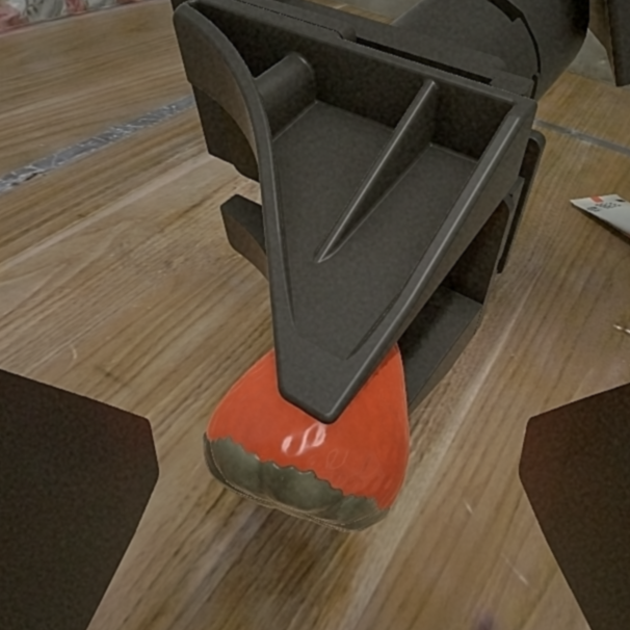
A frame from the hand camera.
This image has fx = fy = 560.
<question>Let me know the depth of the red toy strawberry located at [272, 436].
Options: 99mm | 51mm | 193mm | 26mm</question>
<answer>99mm</answer>
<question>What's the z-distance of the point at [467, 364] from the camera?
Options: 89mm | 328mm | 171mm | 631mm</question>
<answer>328mm</answer>
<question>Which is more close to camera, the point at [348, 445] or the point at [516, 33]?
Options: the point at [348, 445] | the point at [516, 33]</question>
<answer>the point at [348, 445]</answer>
